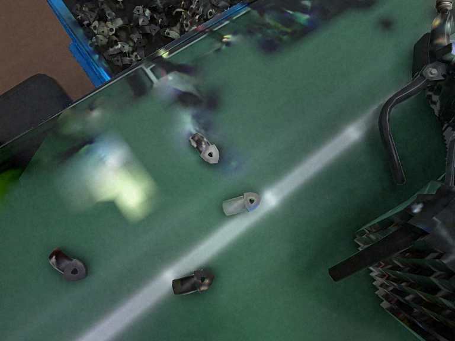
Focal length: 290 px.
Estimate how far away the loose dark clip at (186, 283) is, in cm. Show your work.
Physical size ≈ 3.6 cm
Edges: (171, 286), (213, 279)
Size in pixels = sqrt((213 - 171)^2 + (286 - 279)^2) = 43 px
Distance = focal length * physical size / size in pixels = 290 * 3.6 / 43 = 24.3 cm
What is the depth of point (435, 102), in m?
0.32
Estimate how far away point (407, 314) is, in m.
0.21
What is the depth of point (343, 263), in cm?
21.0
